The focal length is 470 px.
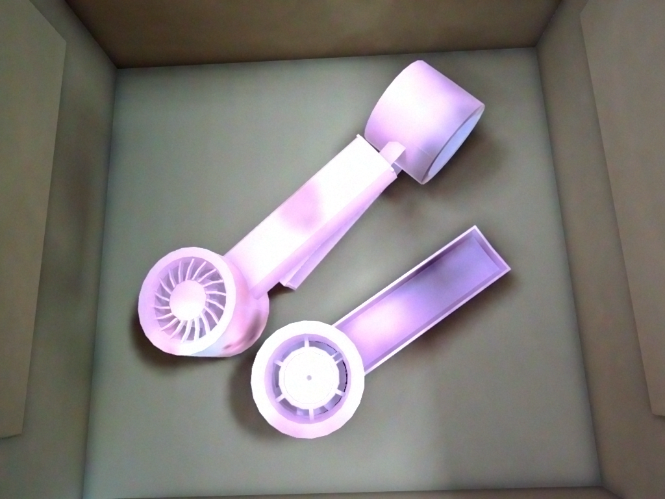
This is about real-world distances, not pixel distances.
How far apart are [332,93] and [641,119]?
0.198 m

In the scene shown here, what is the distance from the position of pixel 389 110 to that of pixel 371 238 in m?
0.086

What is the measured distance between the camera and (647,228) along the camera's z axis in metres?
0.221

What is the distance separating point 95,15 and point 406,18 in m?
0.203

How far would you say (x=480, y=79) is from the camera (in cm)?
34.2

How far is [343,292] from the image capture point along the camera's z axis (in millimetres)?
310

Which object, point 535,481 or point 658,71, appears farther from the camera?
point 535,481

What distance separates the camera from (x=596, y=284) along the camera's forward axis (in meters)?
0.275

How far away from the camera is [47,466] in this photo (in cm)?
25.5

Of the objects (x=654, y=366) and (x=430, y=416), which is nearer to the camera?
(x=654, y=366)

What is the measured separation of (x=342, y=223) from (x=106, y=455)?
207 millimetres

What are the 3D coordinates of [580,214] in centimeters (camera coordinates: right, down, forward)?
(15.4, -2.2, 29.1)

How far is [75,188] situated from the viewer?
11.55 inches

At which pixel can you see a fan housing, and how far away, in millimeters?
(230,310), 251 millimeters

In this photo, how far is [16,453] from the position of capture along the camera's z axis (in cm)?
23.3

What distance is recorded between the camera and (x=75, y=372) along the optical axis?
28.5 cm

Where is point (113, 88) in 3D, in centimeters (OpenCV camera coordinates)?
(-16.3, -11.9, 34.8)

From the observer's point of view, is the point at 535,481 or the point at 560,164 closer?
the point at 535,481
